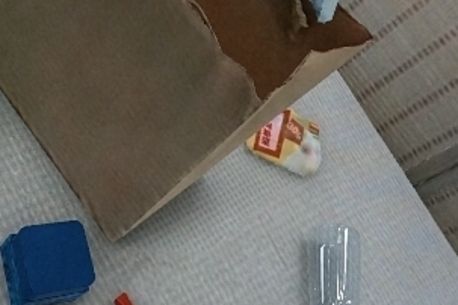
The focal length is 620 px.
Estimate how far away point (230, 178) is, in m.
0.75
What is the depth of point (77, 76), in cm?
55.4
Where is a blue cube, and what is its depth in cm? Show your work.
Location: (44, 255)
Edges: (4, 272), (90, 255)
Size in the image = √((90 − 4)² + (272 − 255)²) = 88 px
Physical size ≈ 8.2 cm
Depth = focal length × physical size ÷ size in the image = 620 × 8.2 ÷ 88 = 57.8 cm
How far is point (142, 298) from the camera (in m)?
0.64
